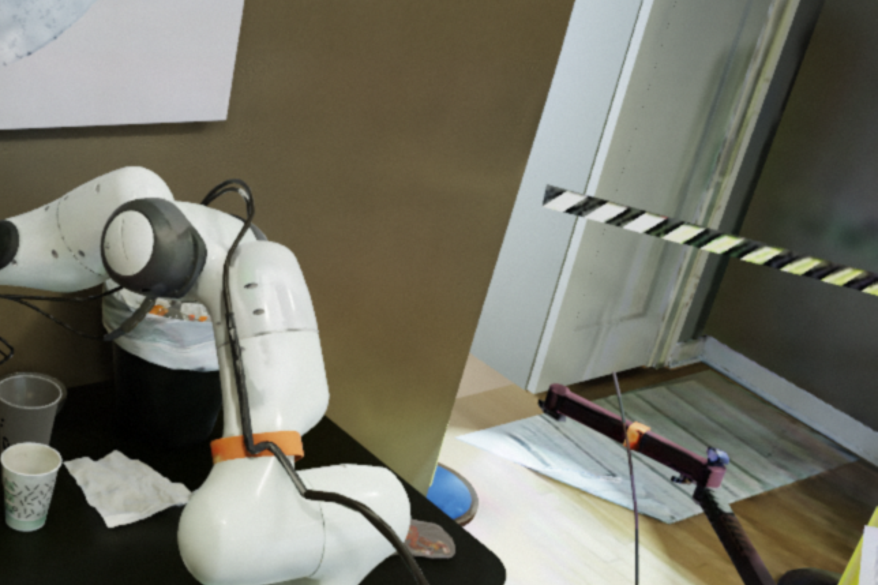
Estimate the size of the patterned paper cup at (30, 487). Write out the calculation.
True size: about 13.1 cm
Edges: (30, 443), (30, 530)
Size in pixels = 530 - 443 = 87 px
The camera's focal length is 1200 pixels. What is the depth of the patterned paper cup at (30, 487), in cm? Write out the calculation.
Distance = focal length * true size / size in pixels = 1200 * 13.1 / 87 = 180.7 cm
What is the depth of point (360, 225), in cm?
251.3
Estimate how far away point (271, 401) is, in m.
1.215
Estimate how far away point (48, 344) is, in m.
2.147
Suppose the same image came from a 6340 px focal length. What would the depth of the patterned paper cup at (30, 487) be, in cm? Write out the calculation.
Distance = focal length * true size / size in pixels = 6340 * 13.1 / 87 = 954.6 cm
